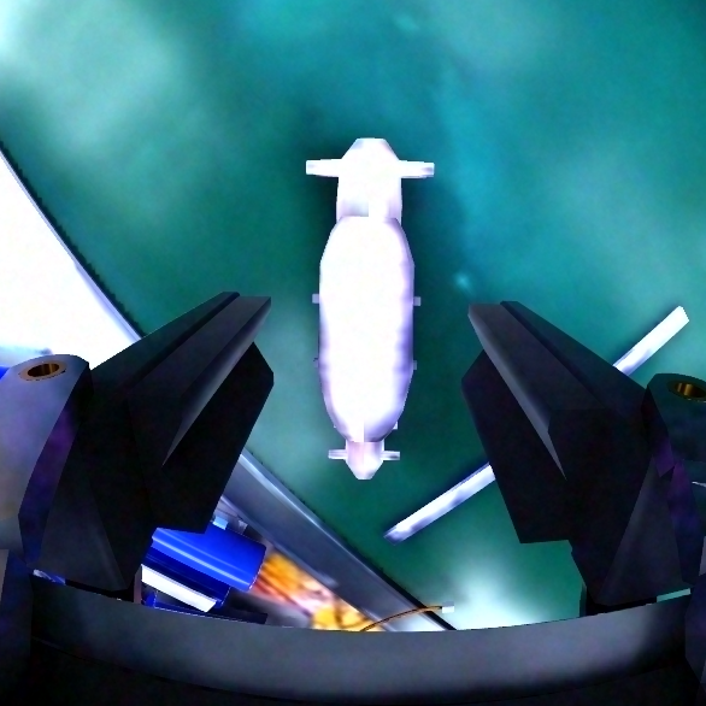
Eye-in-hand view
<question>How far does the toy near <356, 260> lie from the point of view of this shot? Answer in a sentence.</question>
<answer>That's 10.6 cm.</answer>
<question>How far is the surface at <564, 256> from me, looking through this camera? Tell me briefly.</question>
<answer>About 13.5 cm.</answer>
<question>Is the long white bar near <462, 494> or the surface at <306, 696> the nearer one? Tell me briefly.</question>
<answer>the surface at <306, 696></answer>
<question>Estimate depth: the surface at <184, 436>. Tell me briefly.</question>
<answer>Roughly 6.6 cm from the viewpoint.</answer>
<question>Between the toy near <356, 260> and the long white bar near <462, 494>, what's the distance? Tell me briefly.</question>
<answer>approx 10.0 cm</answer>
